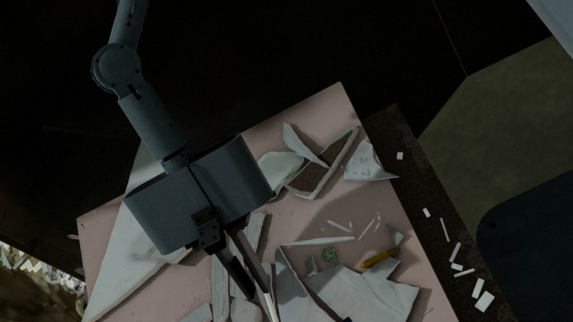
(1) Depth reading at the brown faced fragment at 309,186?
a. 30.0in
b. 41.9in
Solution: a.
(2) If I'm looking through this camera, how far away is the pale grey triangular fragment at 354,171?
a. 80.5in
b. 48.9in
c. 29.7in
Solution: c.
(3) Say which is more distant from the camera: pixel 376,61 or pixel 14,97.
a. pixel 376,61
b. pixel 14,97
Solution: a.
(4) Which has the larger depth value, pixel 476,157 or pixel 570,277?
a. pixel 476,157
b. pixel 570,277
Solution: a.
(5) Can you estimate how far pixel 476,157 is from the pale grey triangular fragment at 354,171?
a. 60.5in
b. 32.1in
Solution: b.
